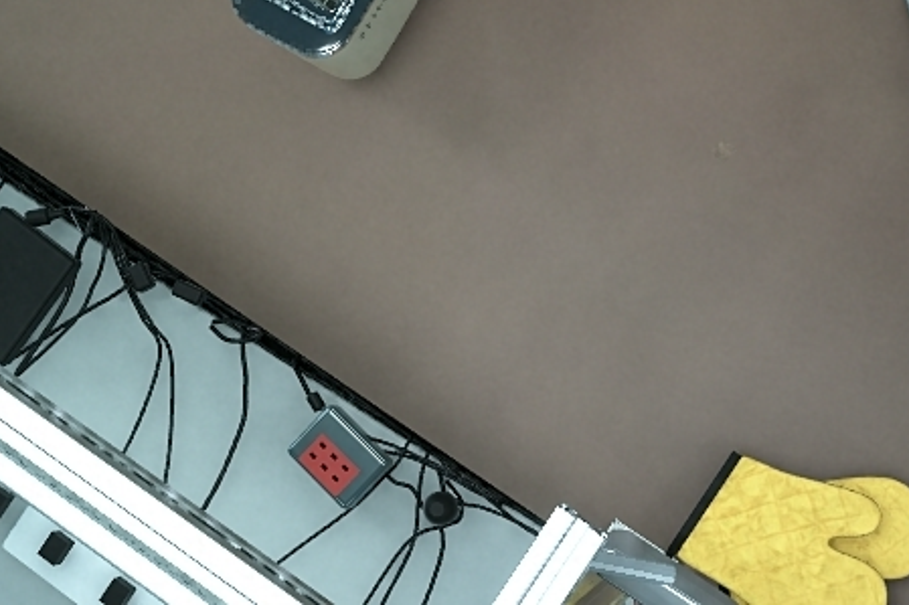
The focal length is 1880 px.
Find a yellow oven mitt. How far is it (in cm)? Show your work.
Location: (788, 561)
Endpoints: (692, 511), (880, 573)
Size in the image = √((880 - 692)² + (573 - 511)²) = 198 px
True size ≈ 20.7 cm
Depth = focal length · true size / size in the image = 1880 · 20.7 / 198 = 196.5 cm
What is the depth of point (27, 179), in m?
2.239
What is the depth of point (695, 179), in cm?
210.3
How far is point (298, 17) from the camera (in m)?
2.008
